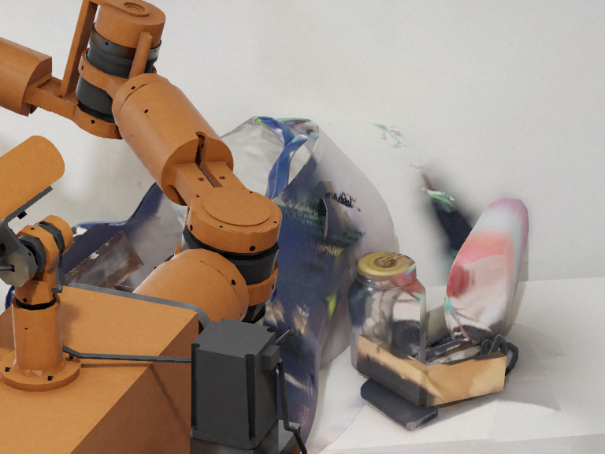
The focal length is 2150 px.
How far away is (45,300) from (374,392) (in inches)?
42.72

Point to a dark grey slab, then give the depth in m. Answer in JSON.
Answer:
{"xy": [395, 411], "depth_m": 2.751}

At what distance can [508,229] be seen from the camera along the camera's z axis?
293.5 centimetres

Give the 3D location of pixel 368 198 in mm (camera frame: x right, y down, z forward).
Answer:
(88, -38, 2880)

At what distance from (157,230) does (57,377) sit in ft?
3.69

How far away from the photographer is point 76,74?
2.42 m

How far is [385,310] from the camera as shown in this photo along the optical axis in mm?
2802

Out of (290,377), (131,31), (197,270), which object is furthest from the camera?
(290,377)

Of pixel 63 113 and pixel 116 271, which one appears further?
pixel 116 271

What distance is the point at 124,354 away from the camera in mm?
1836

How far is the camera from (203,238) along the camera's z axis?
83.74 inches

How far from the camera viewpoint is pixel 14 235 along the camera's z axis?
5.630ft

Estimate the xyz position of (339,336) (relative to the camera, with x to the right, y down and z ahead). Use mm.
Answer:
(49, 146, 2873)

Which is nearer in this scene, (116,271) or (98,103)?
(98,103)

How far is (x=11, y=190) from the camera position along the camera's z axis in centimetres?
174.3

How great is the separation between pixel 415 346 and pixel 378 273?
115 mm

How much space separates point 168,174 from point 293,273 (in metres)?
0.49

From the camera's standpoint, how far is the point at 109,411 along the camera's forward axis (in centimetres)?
175.5
